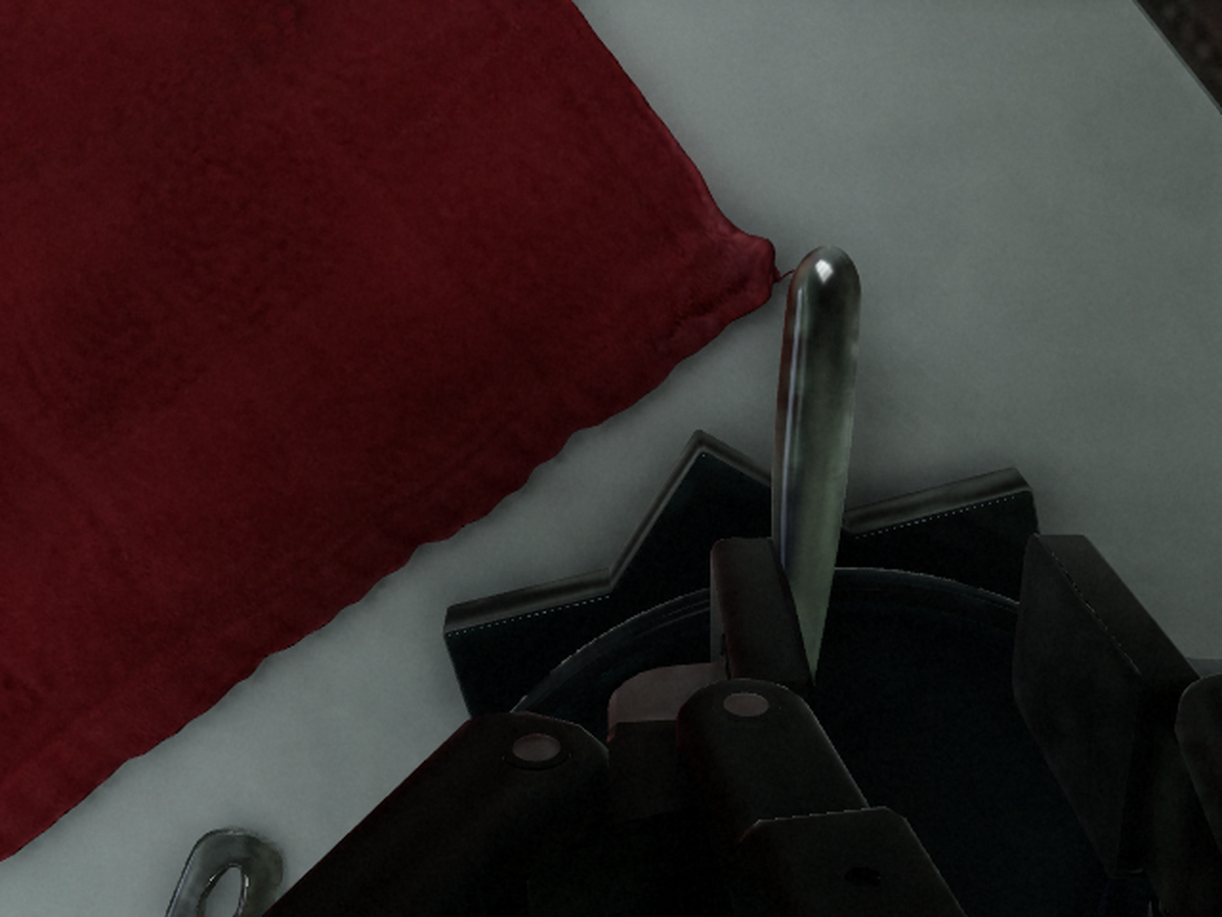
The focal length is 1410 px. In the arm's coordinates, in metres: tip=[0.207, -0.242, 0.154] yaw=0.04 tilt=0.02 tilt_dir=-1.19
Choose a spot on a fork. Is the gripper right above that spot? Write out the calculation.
Fork: pixel (799, 413)
Where the gripper would land: (805, 411)
Gap right in the image ≈ -0.007 m
Gap up in the image ≈ 0.016 m
Image right, in the arm's axes = (cos(yaw), sin(yaw)) = (cos(0.04), sin(0.04)) = (0.999, 0.040)
Image up, in the arm's axes = (-sin(yaw), cos(yaw)) = (-0.040, 0.999)
Move = gap right × image right + gap up × image up = -0.007 × (0.999, 0.040) + 0.016 × (-0.040, 0.999) = (-0.008, 0.016) m
New position = tip + move = (0.207, -0.242) + (-0.008, 0.016) = (0.199, -0.226) m
Length of the move = √((-0.008)² + 0.016²) = 0.018 m
Lined up (within 0.02 m)? 0.018 < 0.02, so yes
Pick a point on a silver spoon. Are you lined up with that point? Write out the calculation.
Silver spoon: pixel (254, 885)
Where the gripper would land: (805, 411)
Gap right in the image ≈ -0.100 m
Gap up in the image ≈ -0.091 m
Image right, in the arm's axes = (cos(yaw), sin(yaw)) = (cos(0.04), sin(0.04)) = (0.999, 0.040)
Image up, in the arm's axes = (-sin(yaw), cos(yaw)) = (-0.040, 0.999)
Move = gap right × image right + gap up × image up = -0.100 × (0.999, 0.040) + (-0.091) × (-0.040, 0.999) = (-0.096, -0.095) m
New position = tip + move = (0.207, -0.242) + (-0.096, -0.095) = (0.111, -0.337) m
Length of the move = √((-0.096)² + (-0.095)²) = 0.135 m
Lined up (within 0.02 m)? 0.135 ≥ 0.02, so no
